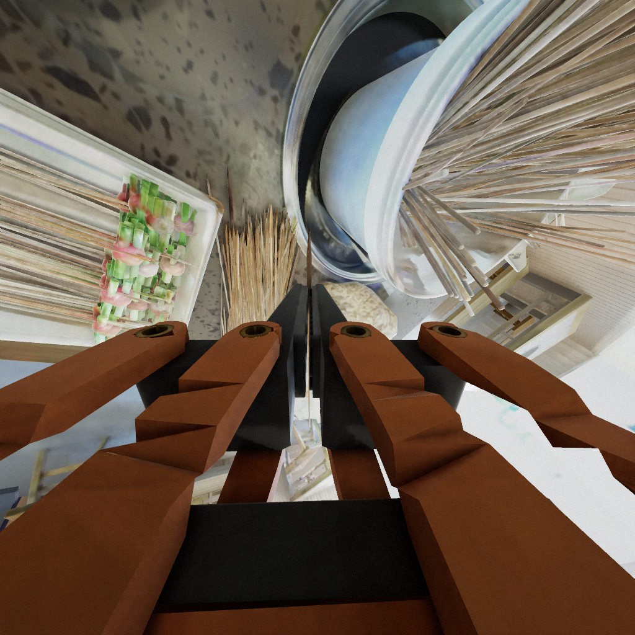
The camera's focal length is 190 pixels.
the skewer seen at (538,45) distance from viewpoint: 8.4 cm
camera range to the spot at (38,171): 17.5 cm
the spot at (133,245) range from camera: 18.7 cm
